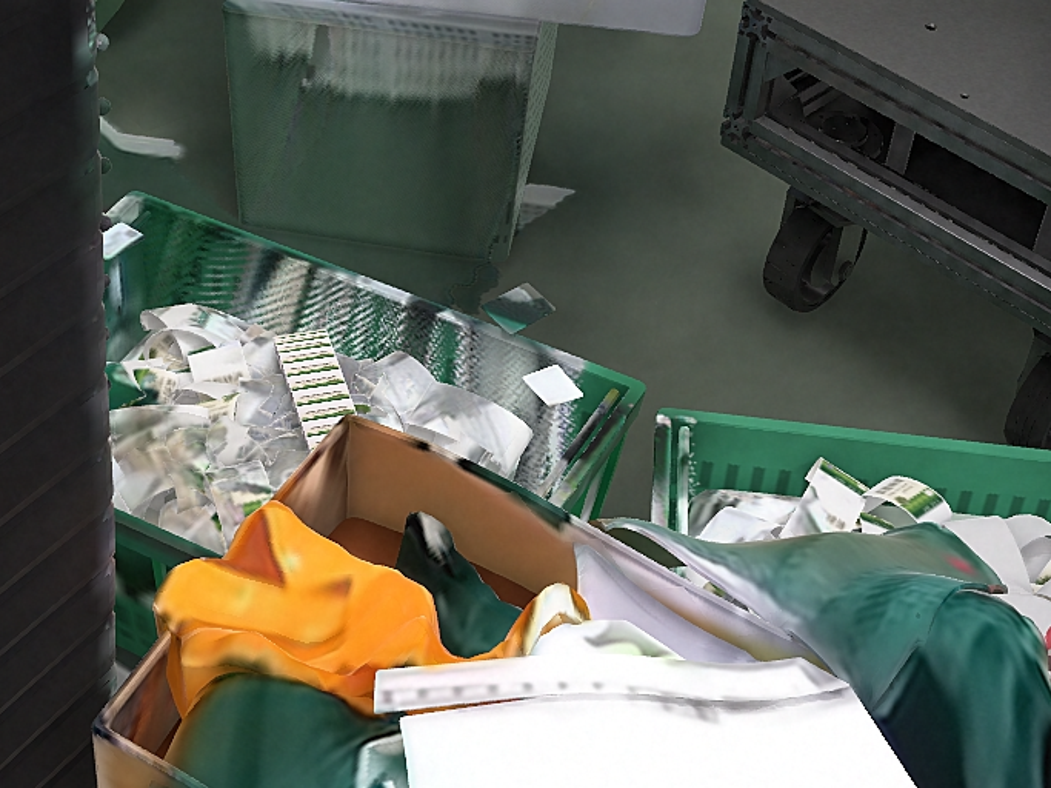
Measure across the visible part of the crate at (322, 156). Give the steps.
True span: about 35.1 cm
Edge pixels: (231, 109), (535, 143)
Span in the image = sqrt((535 - 231)^2 + (143 - 109)^2) = 306 px
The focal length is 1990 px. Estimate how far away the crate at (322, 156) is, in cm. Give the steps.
Depth = focal length * true span / span in the image = 1990 * 35.1 / 306 = 228.3 cm
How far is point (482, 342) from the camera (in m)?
1.91
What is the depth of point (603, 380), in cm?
186.7
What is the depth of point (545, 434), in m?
1.94
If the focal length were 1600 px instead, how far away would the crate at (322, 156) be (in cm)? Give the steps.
Depth = focal length * true span / span in the image = 1600 * 35.1 / 306 = 183.5 cm
